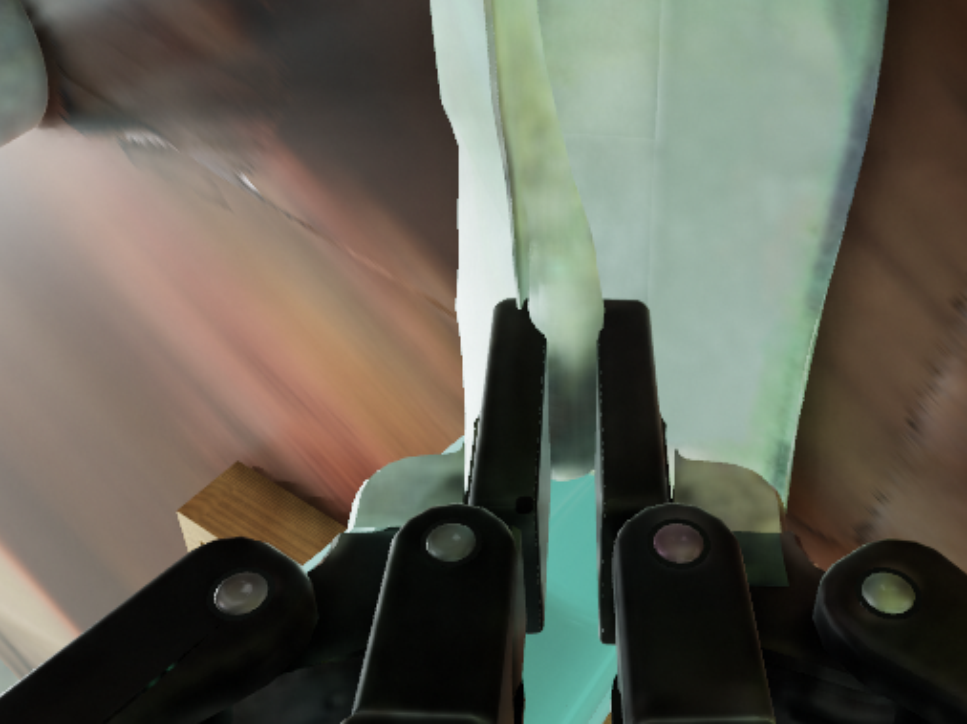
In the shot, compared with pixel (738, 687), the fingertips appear higher.
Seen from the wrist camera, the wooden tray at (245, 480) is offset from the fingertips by 104 mm left.
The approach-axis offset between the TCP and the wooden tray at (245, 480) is 154 mm.
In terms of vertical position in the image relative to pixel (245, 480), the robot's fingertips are further up.
